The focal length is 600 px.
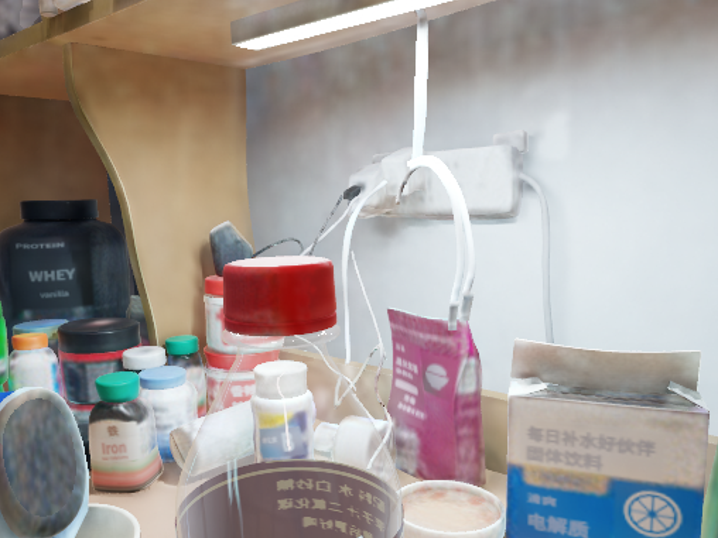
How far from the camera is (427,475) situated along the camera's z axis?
0.588m

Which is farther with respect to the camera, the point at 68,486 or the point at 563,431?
the point at 563,431

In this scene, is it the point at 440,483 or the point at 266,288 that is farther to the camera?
the point at 440,483

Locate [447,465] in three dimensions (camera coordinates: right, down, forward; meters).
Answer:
(0.081, 0.185, 0.571)

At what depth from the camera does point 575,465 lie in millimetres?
444

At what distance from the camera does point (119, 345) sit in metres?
0.703

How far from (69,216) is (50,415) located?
608 mm

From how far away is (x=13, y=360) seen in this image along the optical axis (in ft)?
2.176

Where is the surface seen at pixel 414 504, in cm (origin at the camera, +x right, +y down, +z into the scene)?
(4.8, 20.8, 53.0)

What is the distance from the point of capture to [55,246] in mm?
808

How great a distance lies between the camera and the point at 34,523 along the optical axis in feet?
0.974

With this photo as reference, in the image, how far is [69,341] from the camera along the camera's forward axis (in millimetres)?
688

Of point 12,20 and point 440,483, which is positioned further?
point 12,20

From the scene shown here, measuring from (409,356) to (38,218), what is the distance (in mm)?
585

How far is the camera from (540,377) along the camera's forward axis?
481 millimetres

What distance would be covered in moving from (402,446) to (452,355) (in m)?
0.119

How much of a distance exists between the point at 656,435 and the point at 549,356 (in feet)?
0.277
